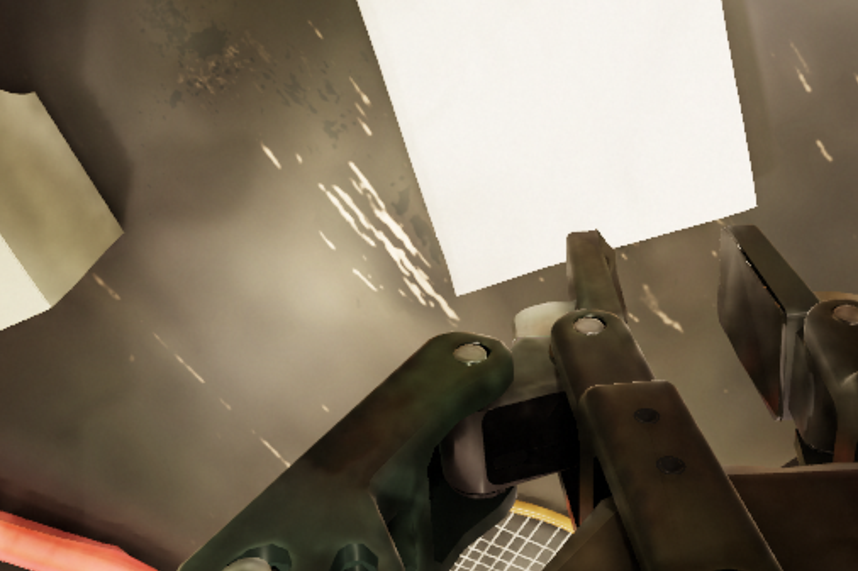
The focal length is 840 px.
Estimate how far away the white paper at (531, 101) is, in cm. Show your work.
Physical span ≈ 16.5 cm
Edge pixels: (404, 140), (727, 43)
Span in pixels = √((727 − 404)² + (140 − 43)²) = 337 px
Depth = focal length × physical span / span in pixels = 840 × 16.5 / 337 = 41.1 cm
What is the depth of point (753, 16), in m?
0.407
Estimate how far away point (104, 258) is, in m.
0.429
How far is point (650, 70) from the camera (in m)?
0.411
